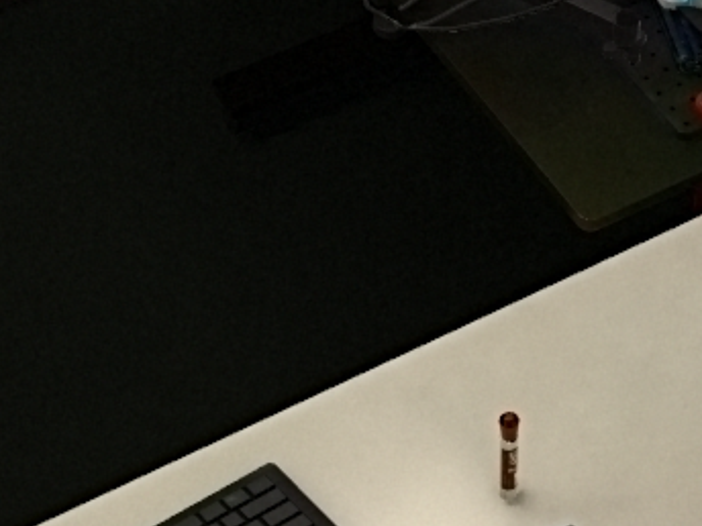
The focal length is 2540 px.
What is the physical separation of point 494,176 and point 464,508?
145.2 cm

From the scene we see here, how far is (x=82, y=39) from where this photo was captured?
3988 millimetres

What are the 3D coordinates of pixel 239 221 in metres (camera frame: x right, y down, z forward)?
(-0.162, -0.061, 3.734)

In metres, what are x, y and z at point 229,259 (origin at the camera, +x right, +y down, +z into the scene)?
(-0.175, -0.004, 3.687)

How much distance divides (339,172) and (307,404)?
136.0 cm

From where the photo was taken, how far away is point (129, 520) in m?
2.377

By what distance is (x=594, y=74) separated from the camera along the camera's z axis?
2709mm

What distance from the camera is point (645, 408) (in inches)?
96.07

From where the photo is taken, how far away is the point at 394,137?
3.832 meters

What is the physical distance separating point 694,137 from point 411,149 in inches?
47.36

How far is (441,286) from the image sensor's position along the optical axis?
364.1cm

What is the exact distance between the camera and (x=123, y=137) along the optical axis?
385.0cm

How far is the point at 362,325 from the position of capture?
3600mm

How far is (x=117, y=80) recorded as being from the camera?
3928mm

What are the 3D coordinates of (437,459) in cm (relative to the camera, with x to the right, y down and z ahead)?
(8.2, 18.7, 241.0)
